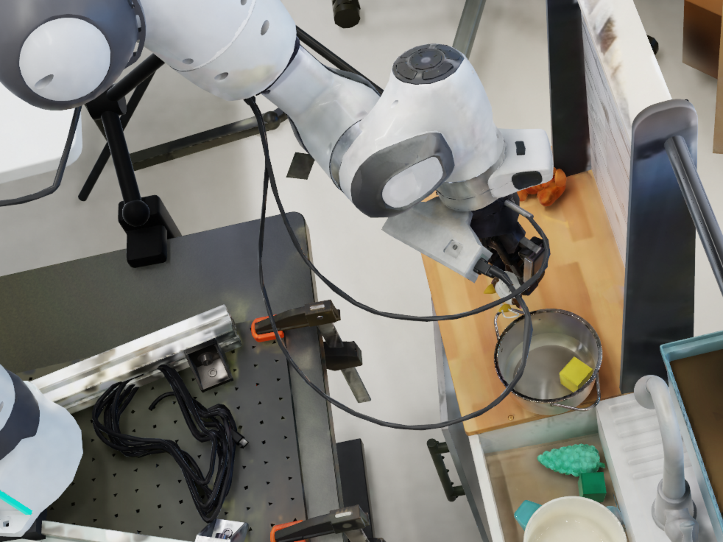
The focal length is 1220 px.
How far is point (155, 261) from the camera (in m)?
1.541
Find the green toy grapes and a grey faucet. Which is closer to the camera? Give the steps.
Green toy grapes: at (563, 463), depth: about 154.4 cm
Grey faucet: at (674, 487), depth: about 131.6 cm
Comparison: 131.6 < 154.4
Closer to the camera: grey faucet
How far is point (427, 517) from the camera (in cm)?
208.0
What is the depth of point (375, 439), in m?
2.167
